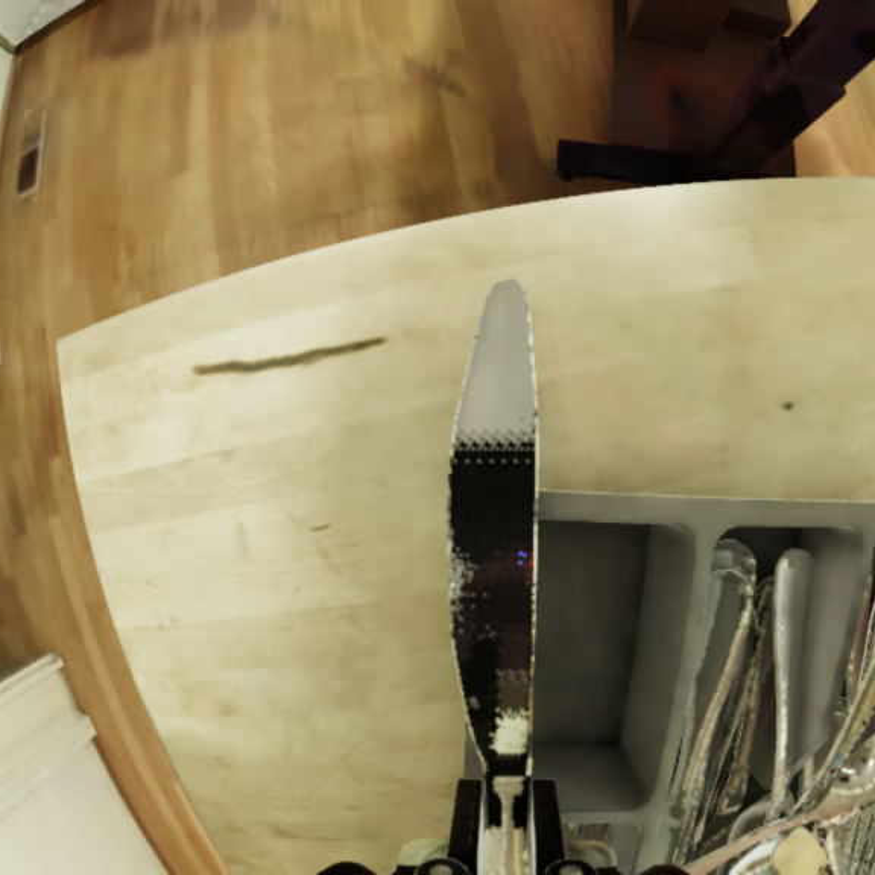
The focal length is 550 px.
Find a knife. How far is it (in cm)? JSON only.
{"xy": [499, 688], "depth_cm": 13.4}
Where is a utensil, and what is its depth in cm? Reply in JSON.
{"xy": [866, 701], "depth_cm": 15.6}
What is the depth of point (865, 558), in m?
0.16
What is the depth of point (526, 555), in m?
0.13
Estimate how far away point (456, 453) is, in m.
0.13
